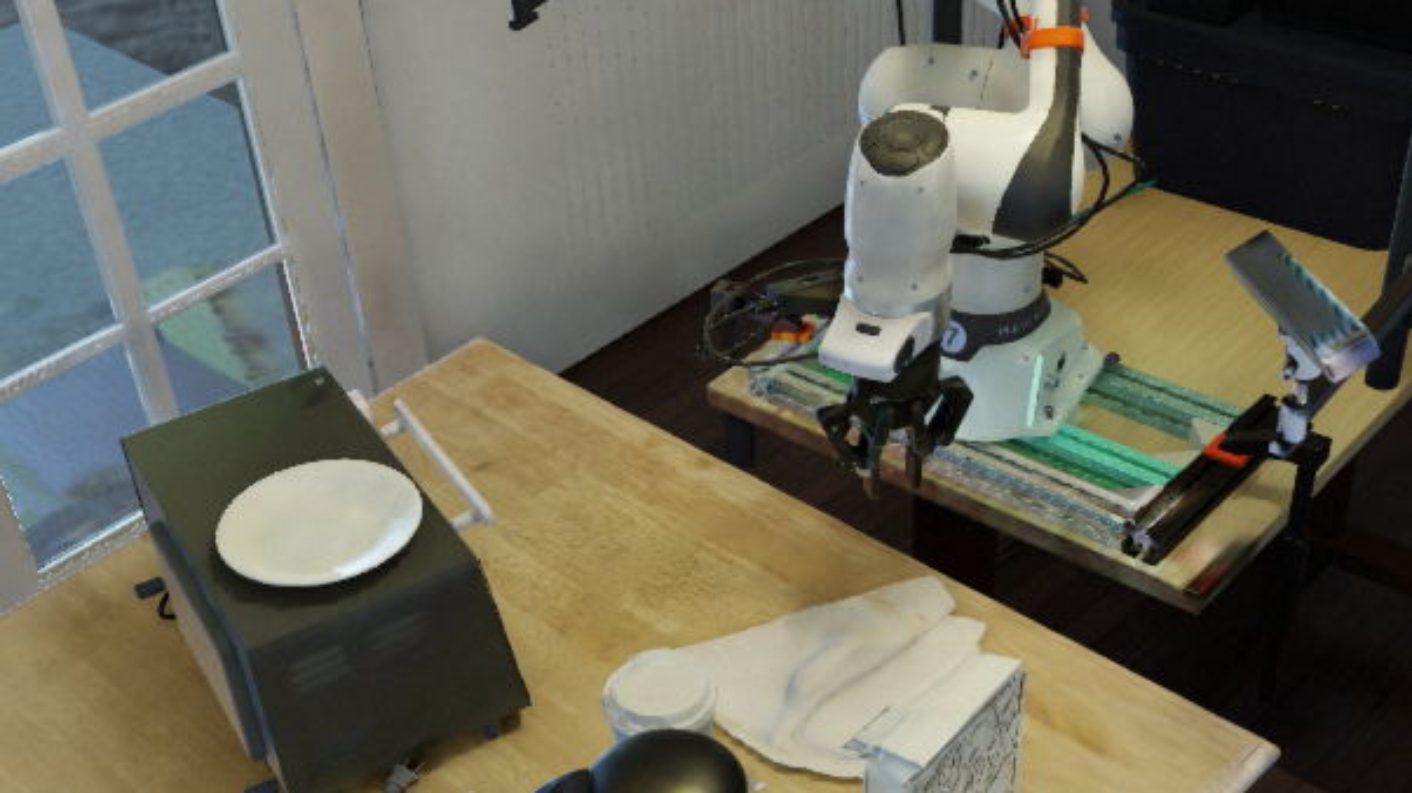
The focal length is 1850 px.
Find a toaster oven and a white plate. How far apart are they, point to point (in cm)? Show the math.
Toaster oven: at (303, 665), depth ≈ 149.0 cm
White plate: at (315, 512), depth ≈ 157.8 cm
Gap across the image ≈ 12.6 cm
Depth gap = 157.8 - 149.0 = 8.8 cm
Straight-line distance = sqrt(gap across the image^2 + depth gap^2) = sqrt(12.6^2 + 8.8^2) = 15.4 cm
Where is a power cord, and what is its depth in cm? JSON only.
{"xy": [397, 784], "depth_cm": 159.4}
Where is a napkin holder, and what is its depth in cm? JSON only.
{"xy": [939, 697], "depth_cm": 138.2}
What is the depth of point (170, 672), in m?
1.76
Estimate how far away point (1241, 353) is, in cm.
205.9
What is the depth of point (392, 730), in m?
1.57
